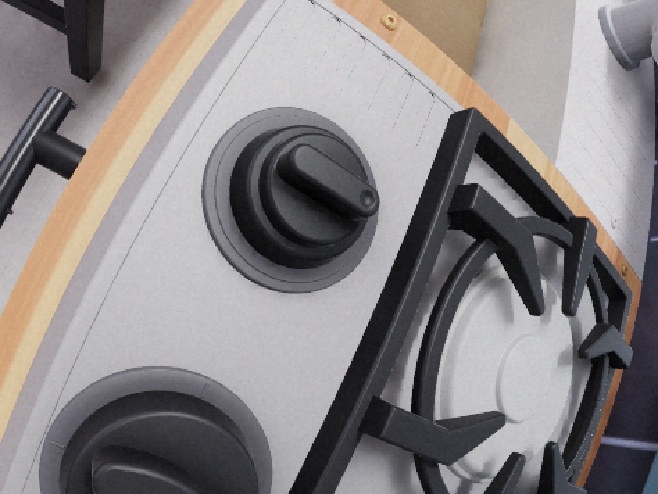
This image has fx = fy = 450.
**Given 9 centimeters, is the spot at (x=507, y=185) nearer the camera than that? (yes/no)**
No

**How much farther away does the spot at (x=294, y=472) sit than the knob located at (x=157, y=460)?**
About 3.0 centimeters

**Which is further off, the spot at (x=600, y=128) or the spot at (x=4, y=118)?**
The spot at (x=4, y=118)

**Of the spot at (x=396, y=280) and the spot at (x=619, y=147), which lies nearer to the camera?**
The spot at (x=396, y=280)

